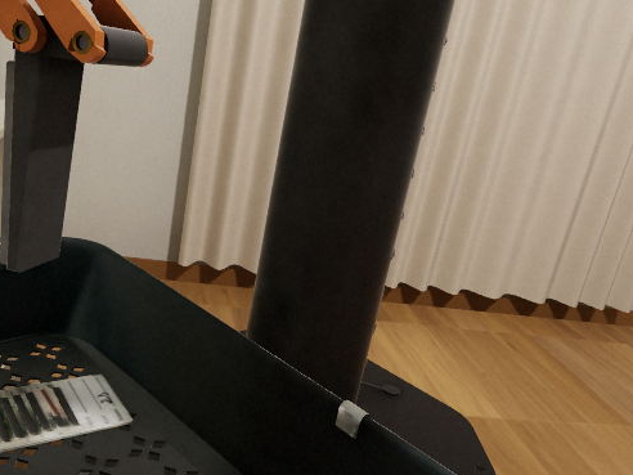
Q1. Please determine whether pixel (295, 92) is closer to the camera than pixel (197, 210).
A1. Yes.

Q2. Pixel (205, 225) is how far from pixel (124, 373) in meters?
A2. Measured in 3D, the distance from pixel (124, 373) to pixel (205, 225) is 1.78 meters.

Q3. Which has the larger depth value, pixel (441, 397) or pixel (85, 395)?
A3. Comparing pixel (85, 395) and pixel (441, 397), the more distant object is pixel (441, 397).

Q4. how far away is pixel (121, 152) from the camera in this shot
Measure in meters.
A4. Relative to the camera, pixel (121, 152) sits at a depth of 2.02 meters.

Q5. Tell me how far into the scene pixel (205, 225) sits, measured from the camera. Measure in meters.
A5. Seen from the camera, pixel (205, 225) lies at a depth of 2.13 meters.

